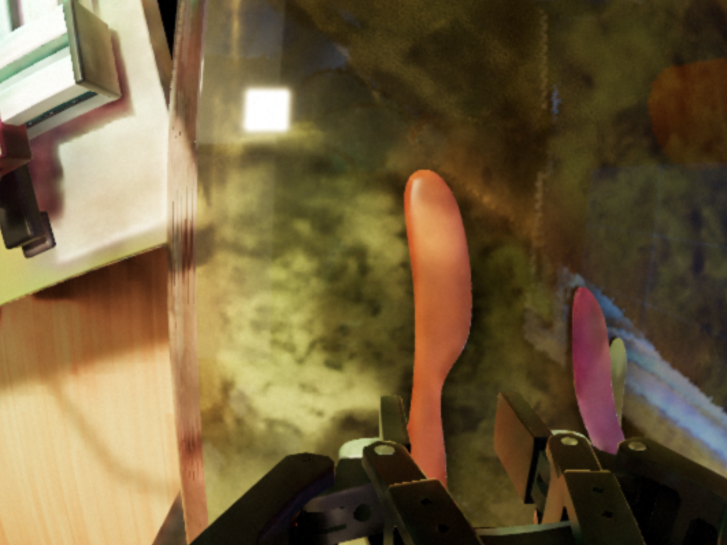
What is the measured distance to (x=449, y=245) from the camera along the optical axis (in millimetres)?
191

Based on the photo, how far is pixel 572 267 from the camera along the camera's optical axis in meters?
0.200

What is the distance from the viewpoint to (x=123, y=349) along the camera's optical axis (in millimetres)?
1117

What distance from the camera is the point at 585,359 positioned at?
20.0cm

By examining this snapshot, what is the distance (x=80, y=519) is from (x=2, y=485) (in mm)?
286

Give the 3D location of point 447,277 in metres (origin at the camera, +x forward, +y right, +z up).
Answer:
(0.192, 0.032, -0.002)

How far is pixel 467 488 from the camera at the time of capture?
21.2 centimetres

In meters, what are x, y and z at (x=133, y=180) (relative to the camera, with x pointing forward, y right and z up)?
(0.198, -0.097, 0.042)

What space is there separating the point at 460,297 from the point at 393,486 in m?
0.110

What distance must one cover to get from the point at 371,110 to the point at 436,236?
54 millimetres

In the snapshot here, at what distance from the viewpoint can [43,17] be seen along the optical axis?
0.490ft

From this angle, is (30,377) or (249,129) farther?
(30,377)

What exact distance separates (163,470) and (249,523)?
1.271 meters

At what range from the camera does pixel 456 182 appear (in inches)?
7.62

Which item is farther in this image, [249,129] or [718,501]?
[249,129]

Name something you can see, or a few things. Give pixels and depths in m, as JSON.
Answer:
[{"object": "orange knife", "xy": [436, 256], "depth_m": 0.191}]

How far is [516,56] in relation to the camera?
188 millimetres
